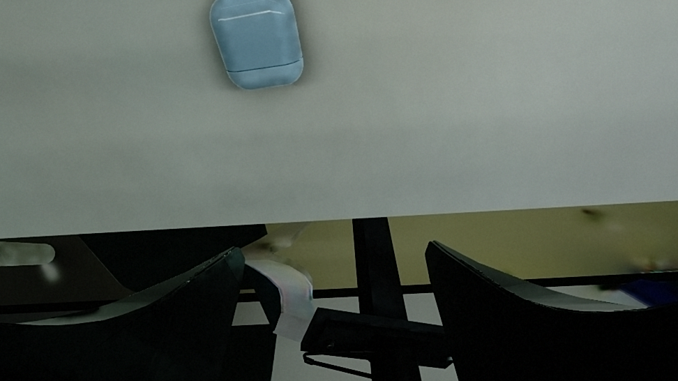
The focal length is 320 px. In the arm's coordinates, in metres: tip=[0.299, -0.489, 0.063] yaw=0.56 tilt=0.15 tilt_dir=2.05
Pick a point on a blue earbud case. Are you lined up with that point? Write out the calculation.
Blue earbud case: at (252, 62)
Going straight down, the gripper lands at: (331, 126)
Gap right in the image ≈ -0.042 m
Gap up in the image ≈ 0.050 m
Image right, in the arm's axes = (cos(yaw), sin(yaw)) = (cos(0.56), sin(0.56)) = (0.847, 0.531)
Image up, in the arm's axes = (-sin(yaw), cos(yaw)) = (-0.531, 0.847)
Move = gap right × image right + gap up × image up = -0.042 × (0.847, 0.531) + 0.050 × (-0.531, 0.847) = (-0.062, 0.020) m
Goal = tip + move = (0.299, -0.489) + (-0.062, 0.020) = (0.237, -0.469) m
Length of the move = √((-0.062)² + 0.020²) = 0.065 m
Lined up (within 0.02 m)? 0.065 ≥ 0.02, so no
